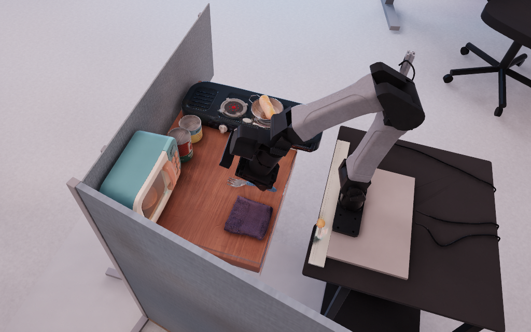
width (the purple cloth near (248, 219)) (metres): 0.106
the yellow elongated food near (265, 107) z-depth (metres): 1.190
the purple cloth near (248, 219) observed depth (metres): 1.046
